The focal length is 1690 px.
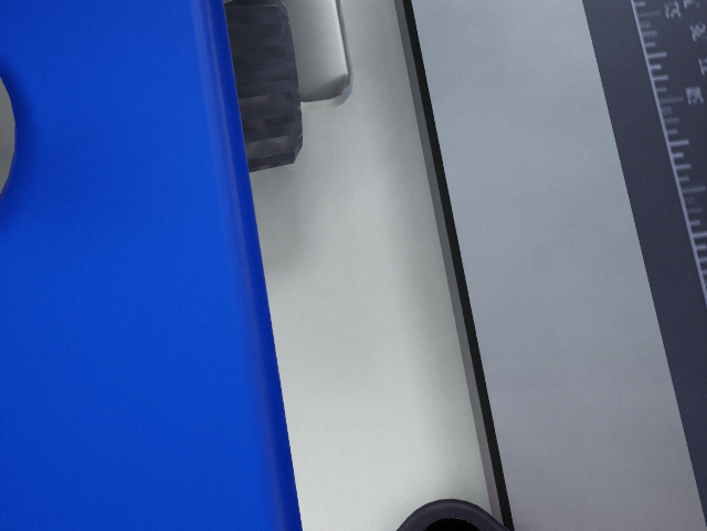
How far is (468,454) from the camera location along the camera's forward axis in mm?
399

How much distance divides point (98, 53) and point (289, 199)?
24.9 centimetres

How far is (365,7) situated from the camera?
0.441 meters

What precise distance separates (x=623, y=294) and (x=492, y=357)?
0.121ft

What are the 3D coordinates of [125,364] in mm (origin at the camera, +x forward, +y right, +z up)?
(160, -22, -9)

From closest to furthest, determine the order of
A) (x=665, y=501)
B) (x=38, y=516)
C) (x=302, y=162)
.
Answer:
(x=38, y=516) < (x=665, y=501) < (x=302, y=162)

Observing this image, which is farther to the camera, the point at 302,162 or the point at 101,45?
the point at 302,162

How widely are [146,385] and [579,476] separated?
0.828ft

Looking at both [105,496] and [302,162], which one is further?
[302,162]

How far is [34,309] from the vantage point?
0.531 ft

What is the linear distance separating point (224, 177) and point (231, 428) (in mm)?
26

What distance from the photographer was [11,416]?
15.8 centimetres

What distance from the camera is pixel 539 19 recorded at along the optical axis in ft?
1.450

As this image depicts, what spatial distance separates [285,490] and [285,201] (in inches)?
10.45

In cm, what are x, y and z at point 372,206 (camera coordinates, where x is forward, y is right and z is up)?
(42.1, 0.5, 1.5)

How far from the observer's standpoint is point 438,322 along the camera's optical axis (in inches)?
16.16

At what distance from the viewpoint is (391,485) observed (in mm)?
395

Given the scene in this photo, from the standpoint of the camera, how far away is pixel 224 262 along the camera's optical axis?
16.4cm

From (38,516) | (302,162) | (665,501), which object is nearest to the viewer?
(38,516)

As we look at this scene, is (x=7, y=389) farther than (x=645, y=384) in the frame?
No

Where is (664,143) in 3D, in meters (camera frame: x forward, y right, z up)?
(0.431, 0.079, 0.031)

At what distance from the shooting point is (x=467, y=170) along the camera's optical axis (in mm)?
425
